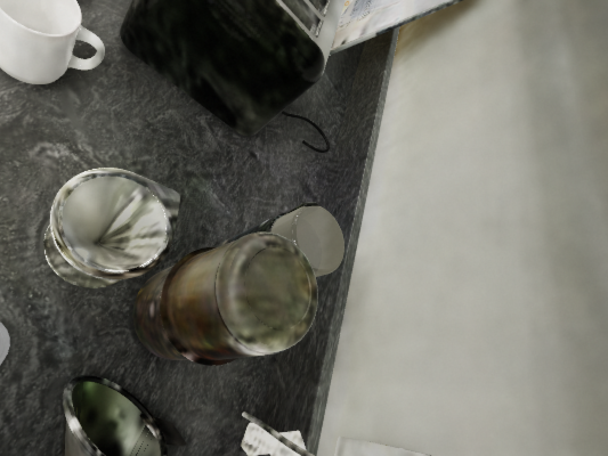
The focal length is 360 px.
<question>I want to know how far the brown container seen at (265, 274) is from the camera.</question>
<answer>28.8 cm</answer>
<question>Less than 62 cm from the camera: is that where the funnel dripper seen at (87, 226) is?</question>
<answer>yes</answer>
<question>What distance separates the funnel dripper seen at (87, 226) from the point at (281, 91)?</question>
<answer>30.1 cm</answer>
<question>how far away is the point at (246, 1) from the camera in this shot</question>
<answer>41.5 cm</answer>
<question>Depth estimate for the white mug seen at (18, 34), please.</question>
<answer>33.1 cm</answer>
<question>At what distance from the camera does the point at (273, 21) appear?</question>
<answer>43.2 cm</answer>
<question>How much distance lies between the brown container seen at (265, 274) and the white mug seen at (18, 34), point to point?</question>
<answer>33.1 cm</answer>
